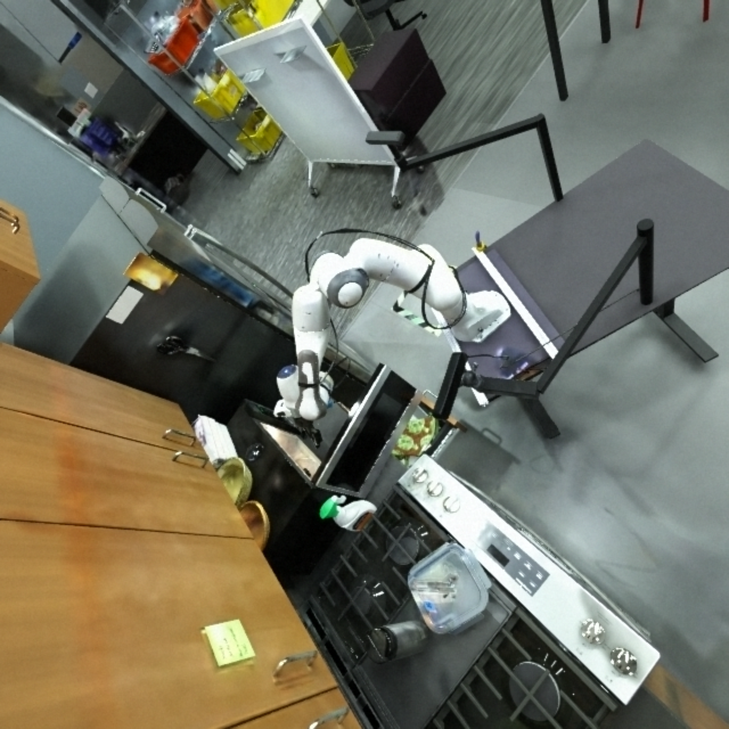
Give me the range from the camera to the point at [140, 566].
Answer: Roughly 2.4 feet.
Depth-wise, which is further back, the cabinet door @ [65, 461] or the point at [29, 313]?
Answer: The point at [29, 313].
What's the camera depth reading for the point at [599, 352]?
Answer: Roughly 6.8 feet.
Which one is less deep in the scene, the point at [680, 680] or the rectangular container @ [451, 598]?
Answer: The rectangular container @ [451, 598].
